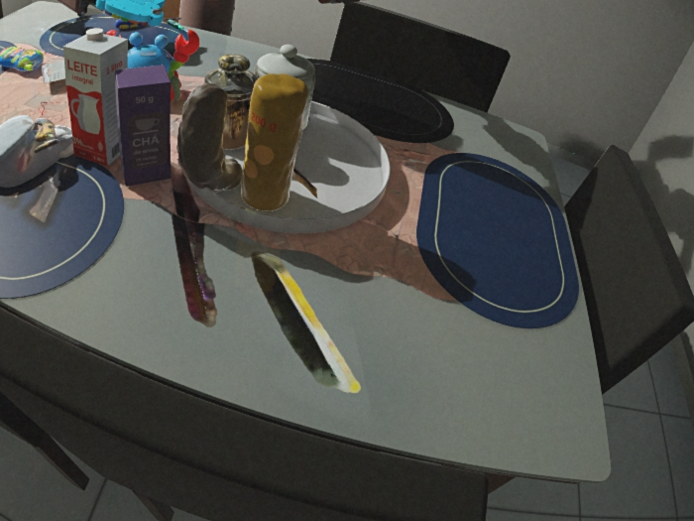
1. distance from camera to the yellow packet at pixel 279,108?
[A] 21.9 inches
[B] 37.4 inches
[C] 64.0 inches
[A]
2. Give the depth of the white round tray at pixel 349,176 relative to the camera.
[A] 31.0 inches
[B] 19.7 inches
[A]
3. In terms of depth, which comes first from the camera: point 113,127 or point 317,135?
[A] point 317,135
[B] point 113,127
[B]
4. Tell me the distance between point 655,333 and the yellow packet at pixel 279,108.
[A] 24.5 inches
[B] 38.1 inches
[A]
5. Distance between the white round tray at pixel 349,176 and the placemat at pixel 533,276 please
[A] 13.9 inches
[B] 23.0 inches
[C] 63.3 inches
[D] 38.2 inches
[A]
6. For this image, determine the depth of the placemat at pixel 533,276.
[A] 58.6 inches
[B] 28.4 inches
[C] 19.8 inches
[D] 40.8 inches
[B]
